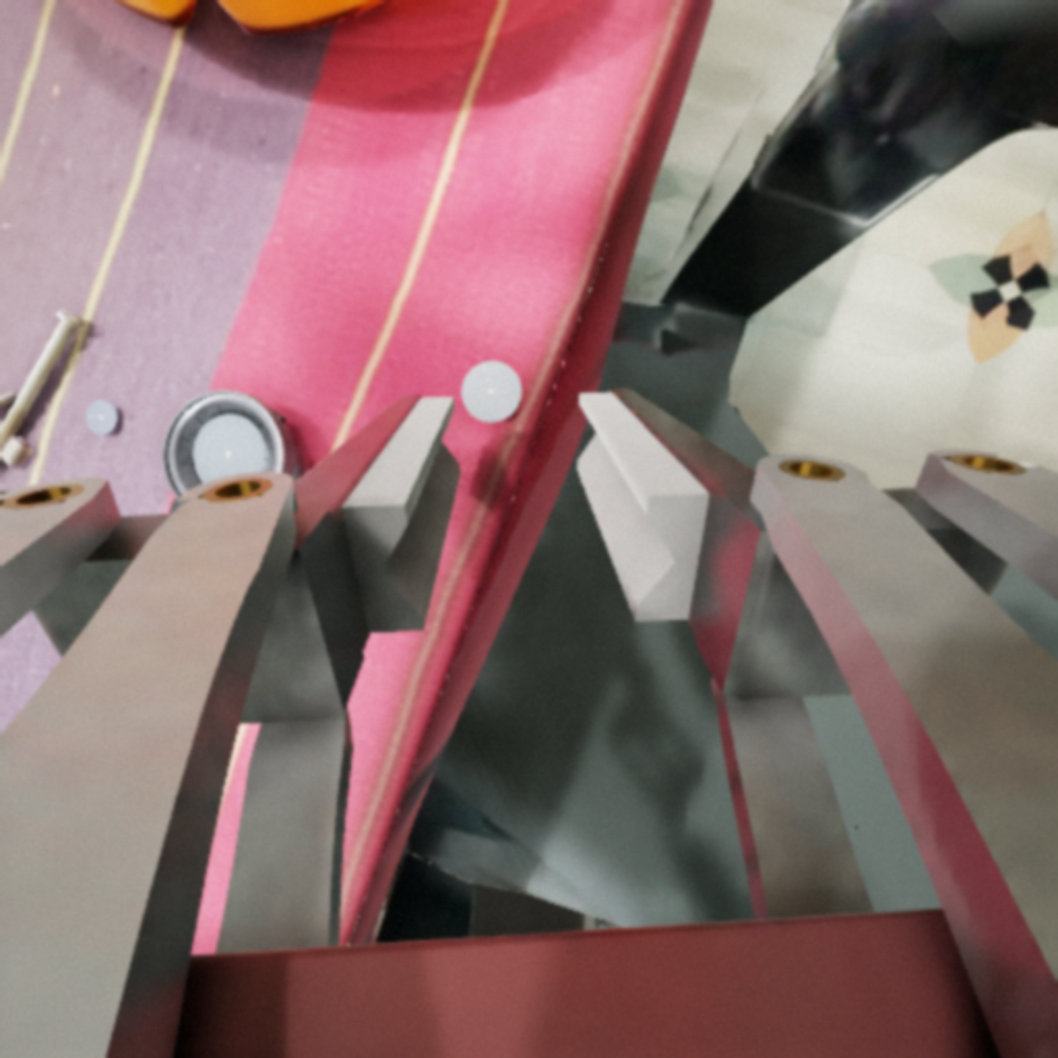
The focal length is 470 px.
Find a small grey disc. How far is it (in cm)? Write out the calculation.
Pixel: (494, 399)
Endpoints: (461, 391), (520, 391)
Apparent size = 520 - 461 = 59 px
Physical size ≈ 1.6 cm
Distance = focal length × physical size / apparent size = 470 × 1.6 / 59 = 12.7 cm
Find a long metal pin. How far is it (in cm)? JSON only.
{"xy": [27, 393], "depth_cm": 14.1}
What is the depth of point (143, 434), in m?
0.142
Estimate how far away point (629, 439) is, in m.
0.079
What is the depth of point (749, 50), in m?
0.720
